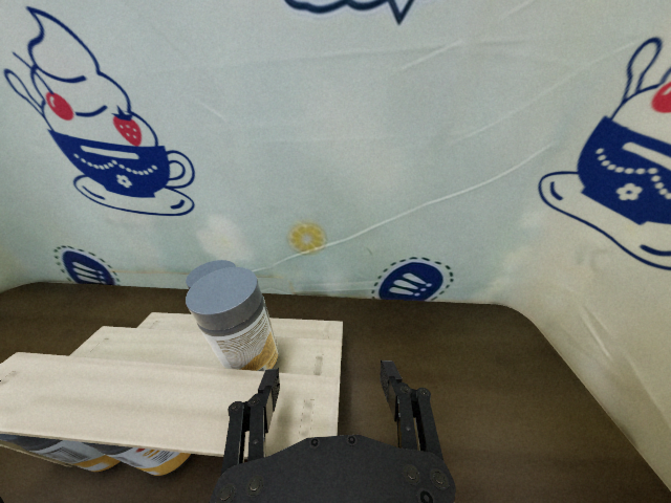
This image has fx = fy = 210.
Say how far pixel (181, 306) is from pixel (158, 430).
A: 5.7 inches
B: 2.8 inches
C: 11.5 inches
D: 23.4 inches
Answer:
C
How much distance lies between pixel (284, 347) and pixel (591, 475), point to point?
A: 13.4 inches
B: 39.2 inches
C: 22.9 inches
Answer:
A
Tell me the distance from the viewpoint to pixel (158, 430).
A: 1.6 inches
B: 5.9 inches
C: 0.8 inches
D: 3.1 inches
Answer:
B
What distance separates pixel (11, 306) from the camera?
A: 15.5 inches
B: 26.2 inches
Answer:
A
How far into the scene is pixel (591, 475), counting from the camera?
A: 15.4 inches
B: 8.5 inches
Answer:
B
